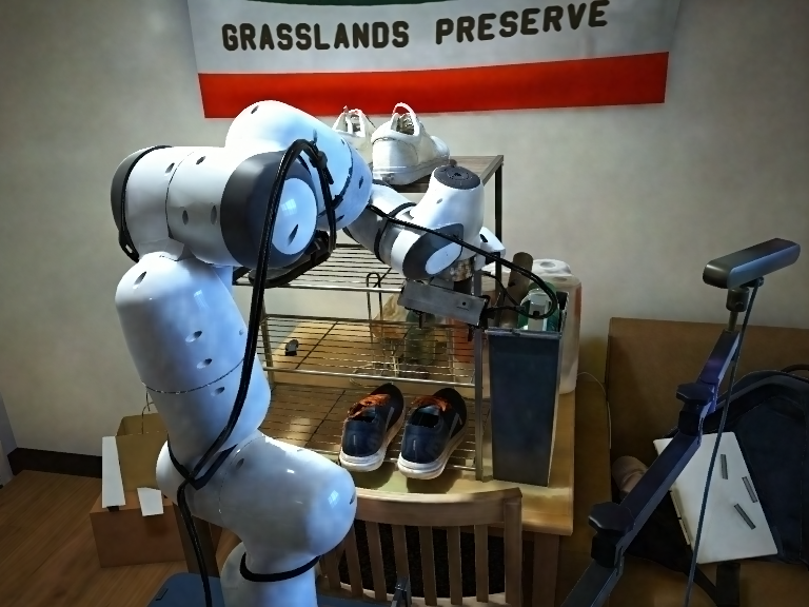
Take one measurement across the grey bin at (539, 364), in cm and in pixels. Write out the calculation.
True span ~ 13.6 cm
Edge pixels: (489, 382), (559, 389)
Apparent span = sqrt((559 - 489)**2 + (389 - 382)**2) = 70 px
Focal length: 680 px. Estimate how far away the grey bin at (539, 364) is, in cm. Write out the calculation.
Distance = focal length * true span / apparent span = 680 * 13.6 / 70 = 132.1 cm
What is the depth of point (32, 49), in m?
2.14
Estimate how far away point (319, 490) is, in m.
0.70
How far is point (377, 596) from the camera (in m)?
1.38
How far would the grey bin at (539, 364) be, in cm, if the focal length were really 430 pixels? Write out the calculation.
Distance = focal length * true span / apparent span = 430 * 13.6 / 70 = 83.5 cm
